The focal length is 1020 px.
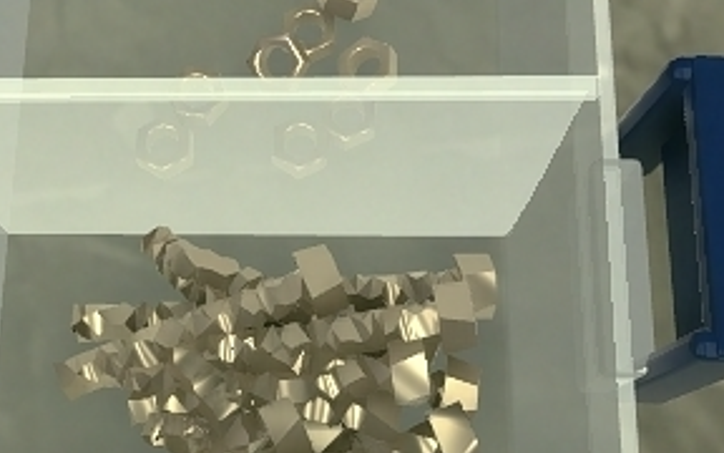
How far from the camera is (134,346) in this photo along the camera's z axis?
11.2cm

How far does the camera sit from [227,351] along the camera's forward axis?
0.374ft

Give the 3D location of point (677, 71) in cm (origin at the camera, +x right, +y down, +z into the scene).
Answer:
(2.6, -1.3, 8.8)

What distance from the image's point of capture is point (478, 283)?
0.389 feet

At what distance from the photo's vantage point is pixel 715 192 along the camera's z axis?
0.08m

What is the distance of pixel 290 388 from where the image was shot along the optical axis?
11.3 cm

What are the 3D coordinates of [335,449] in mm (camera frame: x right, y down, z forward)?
(-3, 25, 114)

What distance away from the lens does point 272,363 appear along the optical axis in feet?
0.38

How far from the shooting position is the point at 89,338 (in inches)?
4.73

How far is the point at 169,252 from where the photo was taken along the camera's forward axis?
12.0 cm

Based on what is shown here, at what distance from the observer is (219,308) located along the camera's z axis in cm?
11.5

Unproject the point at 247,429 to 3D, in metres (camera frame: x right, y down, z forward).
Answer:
(-0.013, 0.022, 0.110)
